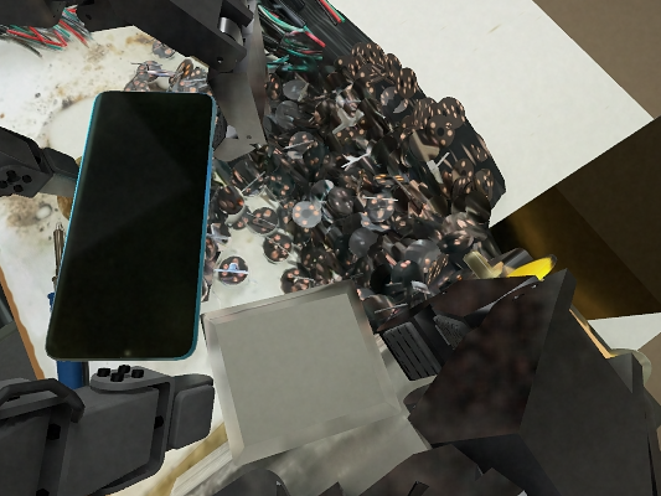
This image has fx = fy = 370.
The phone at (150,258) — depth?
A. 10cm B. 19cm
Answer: B
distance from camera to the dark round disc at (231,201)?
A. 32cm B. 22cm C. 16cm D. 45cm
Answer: A
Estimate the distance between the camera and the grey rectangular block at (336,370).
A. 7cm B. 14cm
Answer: B
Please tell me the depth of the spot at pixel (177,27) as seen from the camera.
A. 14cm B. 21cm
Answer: A
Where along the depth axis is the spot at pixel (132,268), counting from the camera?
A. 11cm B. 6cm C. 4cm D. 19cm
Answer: D
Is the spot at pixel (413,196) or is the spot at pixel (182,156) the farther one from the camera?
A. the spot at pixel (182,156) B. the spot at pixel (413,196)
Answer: B
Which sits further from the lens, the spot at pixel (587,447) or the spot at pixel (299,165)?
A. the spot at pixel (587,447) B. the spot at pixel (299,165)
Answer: B
